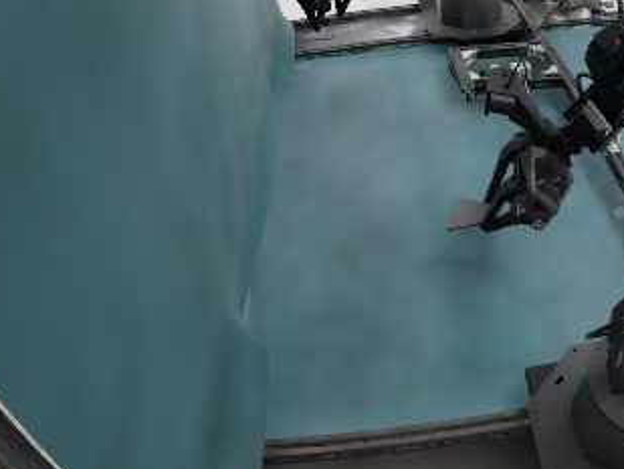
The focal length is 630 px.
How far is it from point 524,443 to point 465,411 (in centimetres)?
6.9

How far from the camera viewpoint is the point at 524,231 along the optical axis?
0.776m

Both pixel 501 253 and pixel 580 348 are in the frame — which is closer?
pixel 580 348

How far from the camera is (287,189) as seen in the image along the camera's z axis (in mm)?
931

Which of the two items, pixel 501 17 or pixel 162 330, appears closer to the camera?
pixel 162 330

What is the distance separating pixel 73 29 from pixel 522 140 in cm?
48.3

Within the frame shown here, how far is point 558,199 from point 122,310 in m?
0.457

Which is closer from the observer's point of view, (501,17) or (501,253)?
(501,253)

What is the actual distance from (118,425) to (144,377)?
0.195ft

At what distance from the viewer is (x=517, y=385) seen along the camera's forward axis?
0.614 meters

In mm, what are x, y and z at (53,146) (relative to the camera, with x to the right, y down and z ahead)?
(-155, -50, 355)

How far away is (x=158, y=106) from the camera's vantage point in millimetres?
548

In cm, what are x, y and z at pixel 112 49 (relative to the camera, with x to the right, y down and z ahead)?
(-15.4, -13.7, 45.0)

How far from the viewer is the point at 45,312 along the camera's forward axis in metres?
0.329

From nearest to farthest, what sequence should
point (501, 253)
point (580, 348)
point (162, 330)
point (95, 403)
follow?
1. point (95, 403)
2. point (162, 330)
3. point (580, 348)
4. point (501, 253)

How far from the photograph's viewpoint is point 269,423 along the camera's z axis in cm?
63.8

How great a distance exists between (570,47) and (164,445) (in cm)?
103.6

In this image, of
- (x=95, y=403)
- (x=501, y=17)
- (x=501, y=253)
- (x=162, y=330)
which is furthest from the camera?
(x=501, y=17)

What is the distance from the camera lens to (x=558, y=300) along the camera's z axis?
683mm

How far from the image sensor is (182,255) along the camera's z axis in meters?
0.576

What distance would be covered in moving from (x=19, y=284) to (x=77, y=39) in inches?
7.02

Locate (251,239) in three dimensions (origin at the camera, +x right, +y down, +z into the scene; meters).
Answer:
(-0.080, 0.007, 0.831)

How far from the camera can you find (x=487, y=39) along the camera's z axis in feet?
3.895
